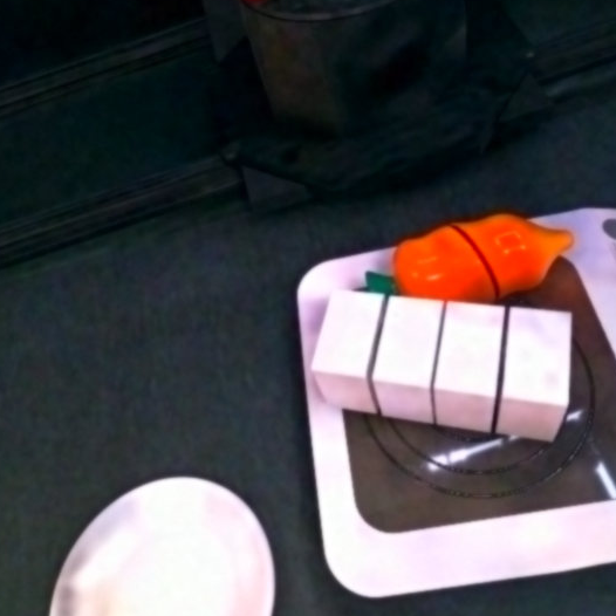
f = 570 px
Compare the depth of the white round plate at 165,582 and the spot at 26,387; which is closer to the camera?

The white round plate at 165,582.

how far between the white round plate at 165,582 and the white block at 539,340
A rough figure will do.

Approx. 0.19 m.

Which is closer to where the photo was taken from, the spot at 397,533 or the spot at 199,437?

The spot at 397,533.

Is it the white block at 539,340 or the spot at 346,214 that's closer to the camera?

The white block at 539,340.

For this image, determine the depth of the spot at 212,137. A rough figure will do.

Approx. 0.42 m.

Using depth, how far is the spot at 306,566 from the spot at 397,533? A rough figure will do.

Approx. 0.06 m.

